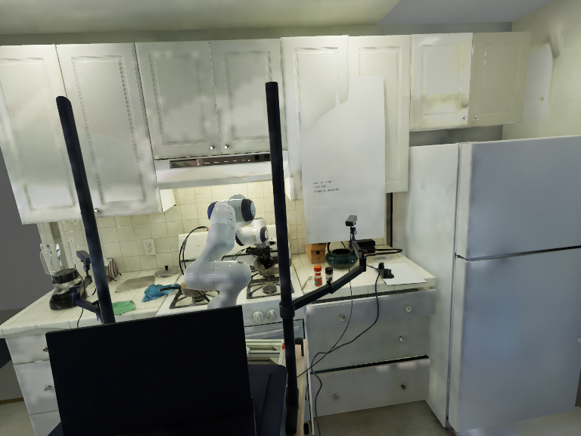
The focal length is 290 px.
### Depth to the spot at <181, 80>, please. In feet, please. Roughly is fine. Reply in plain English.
The distance between the lens and the spot at <181, 80> is 5 ft.

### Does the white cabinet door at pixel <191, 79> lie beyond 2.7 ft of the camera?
yes

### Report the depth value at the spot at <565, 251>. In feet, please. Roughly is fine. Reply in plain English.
Looking through the camera, the spot at <565, 251> is about 5 ft away.

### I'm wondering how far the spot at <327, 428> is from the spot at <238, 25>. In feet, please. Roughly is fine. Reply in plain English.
The direct distance between the spot at <238, 25> and the spot at <327, 428> works out to 8 ft.

